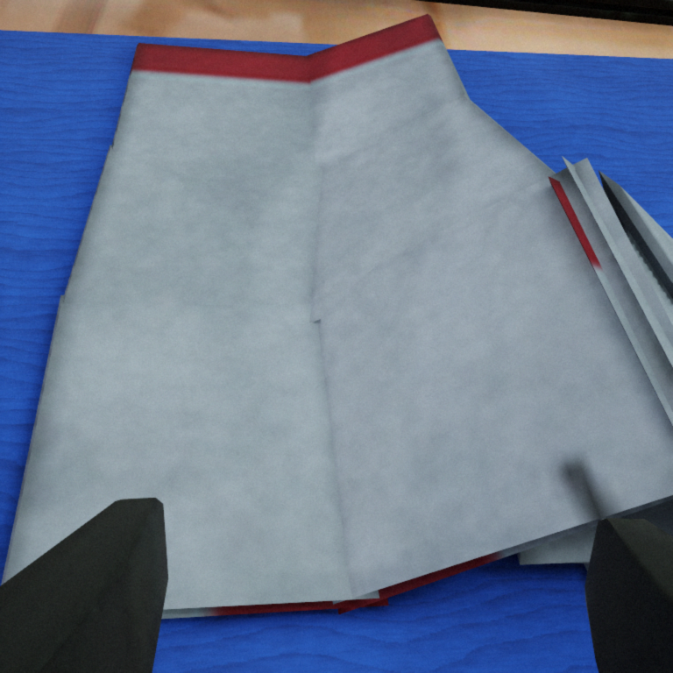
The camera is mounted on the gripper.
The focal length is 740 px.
Could you check which is nearer to the camera, the point at (235, 666) or the point at (620, 36)?
[A] the point at (235, 666) [B] the point at (620, 36)
A
Distance of the point at (620, 36) relative to the point at (482, 422)?
[A] 52 cm [B] 108 cm [C] 222 cm
A
Give me the depth of the point at (569, 180).
[A] 10 cm [B] 19 cm
B
What's the z-distance of the point at (485, 527) from the camera?
[A] 15 cm [B] 29 cm [C] 55 cm
A
Which is more close to camera, the point at (76, 280) or the point at (482, 422)?
[A] the point at (76, 280) [B] the point at (482, 422)
B
How much distance separates the camera from the point at (513, 281)?
[A] 18 cm [B] 28 cm [C] 7 cm [D] 11 cm
A
